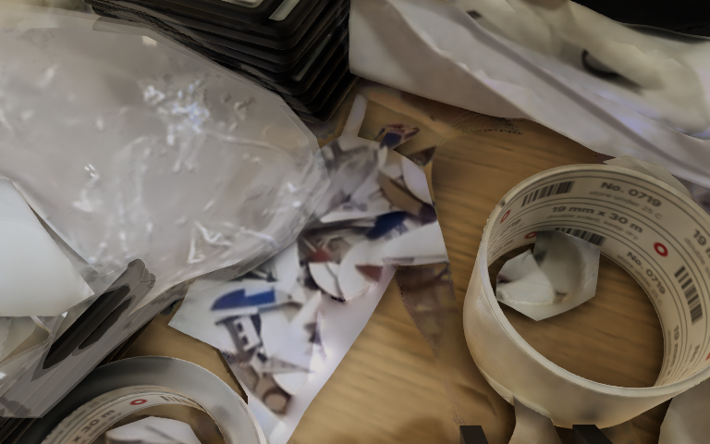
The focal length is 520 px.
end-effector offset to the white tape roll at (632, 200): Right by 5 centimetres, up by 9 centimetres, forward by 2 centimetres
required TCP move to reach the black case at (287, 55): Left by 10 centimetres, up by 16 centimetres, forward by 7 centimetres
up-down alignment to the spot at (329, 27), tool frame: Up by 19 centimetres
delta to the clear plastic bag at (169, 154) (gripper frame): Left by 14 centimetres, up by 11 centimetres, forward by 1 centimetre
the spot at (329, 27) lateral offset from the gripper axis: Left by 8 centimetres
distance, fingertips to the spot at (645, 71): 20 centimetres
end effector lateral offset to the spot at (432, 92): Left by 3 centimetres
